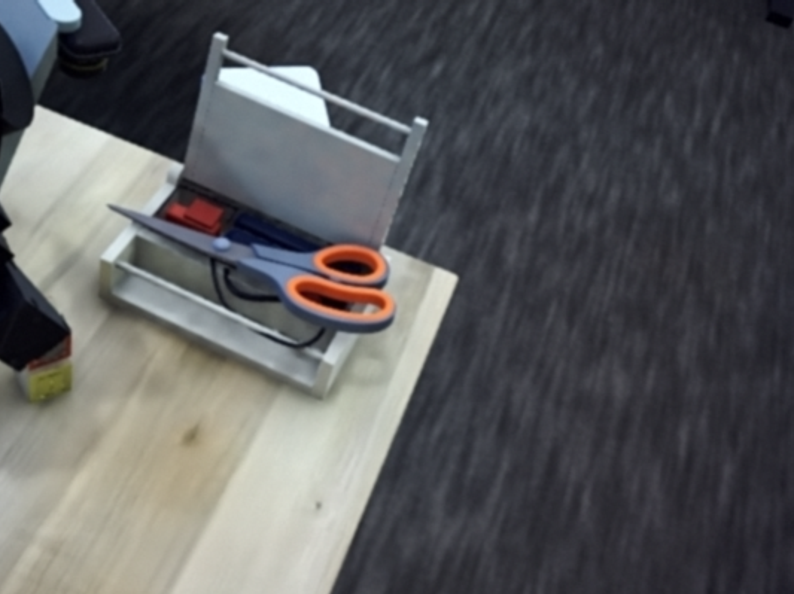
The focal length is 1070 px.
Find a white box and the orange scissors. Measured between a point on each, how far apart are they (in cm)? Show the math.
White box: at (286, 174), depth: about 77.8 cm
Orange scissors: at (294, 274), depth: about 74.6 cm
Gap across the image: about 7.4 cm
Depth gap = 77.8 - 74.6 = 3.2 cm
Straight-line distance = sqrt(gap across the image^2 + depth gap^2) = sqrt(7.4^2 + 3.2^2) = 8.1 cm
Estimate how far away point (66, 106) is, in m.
2.206
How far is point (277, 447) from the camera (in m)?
0.724
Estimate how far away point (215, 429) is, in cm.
72.4
